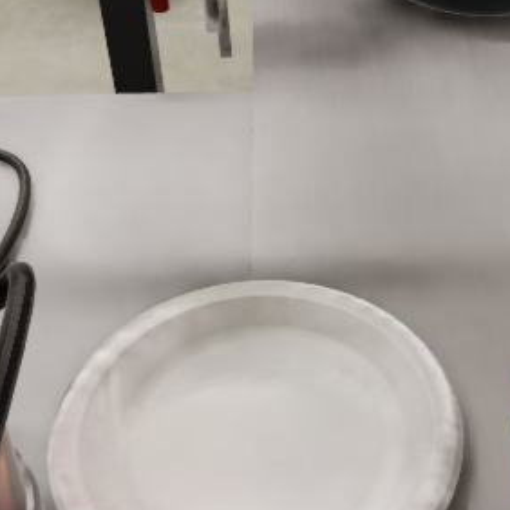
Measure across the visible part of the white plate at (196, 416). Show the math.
Physical size ≈ 23.2 cm
Opposite edges: (49, 450), (462, 450)
Size in pixels = 462 - 49 = 413 px
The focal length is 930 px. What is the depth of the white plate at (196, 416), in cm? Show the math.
Distance = focal length × physical size / size in pixels = 930 × 23.2 / 413 = 52.2 cm
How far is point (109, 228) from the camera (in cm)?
69.4
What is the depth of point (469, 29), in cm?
93.8
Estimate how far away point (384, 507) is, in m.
0.515
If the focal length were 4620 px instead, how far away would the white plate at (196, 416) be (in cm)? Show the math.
Distance = focal length × physical size / size in pixels = 4620 × 23.2 / 413 = 259.5 cm
